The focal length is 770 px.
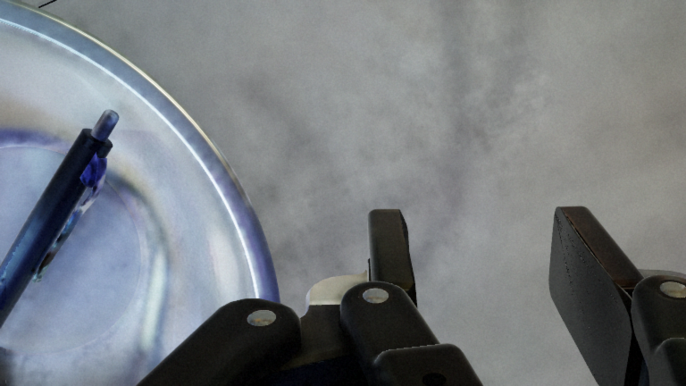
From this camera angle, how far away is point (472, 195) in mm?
291

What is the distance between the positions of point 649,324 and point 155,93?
0.14m

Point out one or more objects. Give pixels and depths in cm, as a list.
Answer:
- blue pen (19, 274): 25.7 cm

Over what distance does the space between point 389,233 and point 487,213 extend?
0.15 metres

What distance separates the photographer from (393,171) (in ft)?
0.95

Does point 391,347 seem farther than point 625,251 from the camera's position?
No

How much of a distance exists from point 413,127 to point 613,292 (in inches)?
6.26

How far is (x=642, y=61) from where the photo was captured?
11.03 inches

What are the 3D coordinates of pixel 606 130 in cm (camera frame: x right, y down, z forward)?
(9.8, -2.3, 28.6)

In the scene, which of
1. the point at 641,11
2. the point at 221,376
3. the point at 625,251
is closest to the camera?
the point at 221,376

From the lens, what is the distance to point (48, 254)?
25.5 cm

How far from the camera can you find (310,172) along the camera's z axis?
288 millimetres

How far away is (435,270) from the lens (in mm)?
299

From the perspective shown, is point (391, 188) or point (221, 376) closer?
point (221, 376)

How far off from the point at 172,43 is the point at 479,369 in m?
0.17

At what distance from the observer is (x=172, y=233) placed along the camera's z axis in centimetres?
28.4

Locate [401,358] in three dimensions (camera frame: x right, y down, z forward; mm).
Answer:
(8, 22, 100)

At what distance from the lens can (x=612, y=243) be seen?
146 mm
